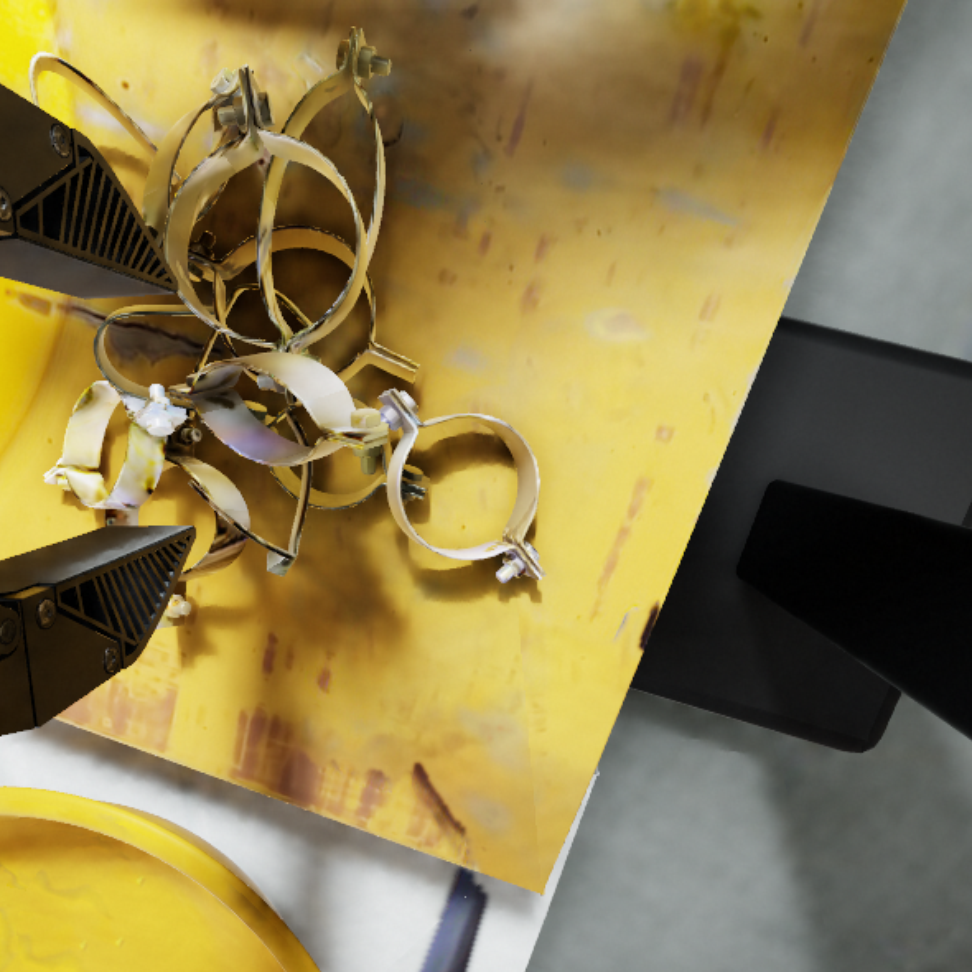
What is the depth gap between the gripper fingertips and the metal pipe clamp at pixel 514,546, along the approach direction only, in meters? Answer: about 0.114m
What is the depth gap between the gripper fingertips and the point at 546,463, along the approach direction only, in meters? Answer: about 0.137m
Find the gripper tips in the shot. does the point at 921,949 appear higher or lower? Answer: lower
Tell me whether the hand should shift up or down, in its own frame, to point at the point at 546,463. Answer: down
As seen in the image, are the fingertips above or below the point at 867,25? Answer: below
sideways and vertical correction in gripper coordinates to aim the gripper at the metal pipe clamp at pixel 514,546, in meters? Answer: 0.105m to the right, 0.058m down
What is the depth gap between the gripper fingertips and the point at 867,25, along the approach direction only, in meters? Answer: about 0.137m
